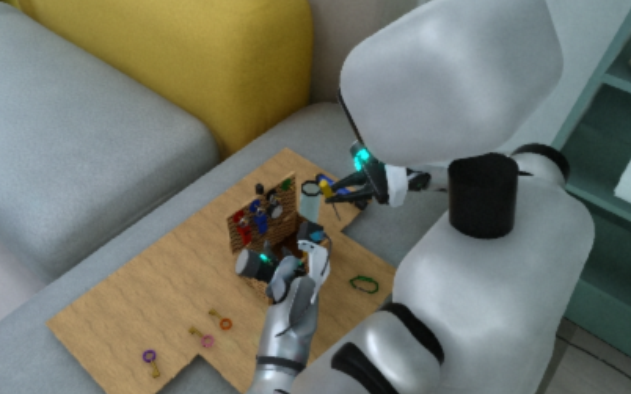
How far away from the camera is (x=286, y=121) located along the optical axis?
136.8 centimetres

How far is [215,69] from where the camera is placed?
1234mm

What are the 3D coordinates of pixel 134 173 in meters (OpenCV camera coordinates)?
(-0.459, -0.059, 1.182)

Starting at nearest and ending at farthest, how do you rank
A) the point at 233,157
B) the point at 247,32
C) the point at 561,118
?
the point at 247,32, the point at 233,157, the point at 561,118

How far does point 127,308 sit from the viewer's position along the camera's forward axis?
868mm

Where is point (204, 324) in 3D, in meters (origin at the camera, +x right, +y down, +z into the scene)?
(-0.204, 0.234, 0.861)

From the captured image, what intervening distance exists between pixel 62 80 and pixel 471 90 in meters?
1.365

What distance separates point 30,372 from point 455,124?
827mm

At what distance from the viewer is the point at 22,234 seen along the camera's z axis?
1069mm

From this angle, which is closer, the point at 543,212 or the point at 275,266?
the point at 543,212

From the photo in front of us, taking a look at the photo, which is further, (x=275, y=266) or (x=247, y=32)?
(x=247, y=32)

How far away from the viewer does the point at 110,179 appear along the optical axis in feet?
3.762

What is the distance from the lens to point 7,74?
1.380 metres

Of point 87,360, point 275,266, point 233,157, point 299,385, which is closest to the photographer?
point 299,385

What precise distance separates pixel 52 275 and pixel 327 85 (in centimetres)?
92.9

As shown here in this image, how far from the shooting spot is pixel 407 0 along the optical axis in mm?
1296

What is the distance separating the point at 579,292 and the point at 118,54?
4.943 feet

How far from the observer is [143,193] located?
1.204 m

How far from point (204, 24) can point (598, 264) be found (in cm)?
120.3

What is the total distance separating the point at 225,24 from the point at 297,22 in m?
0.203

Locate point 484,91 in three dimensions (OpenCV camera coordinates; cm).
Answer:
(12.2, -7.6, 36.0)

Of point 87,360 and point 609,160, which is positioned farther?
point 609,160

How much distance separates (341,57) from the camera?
1381mm
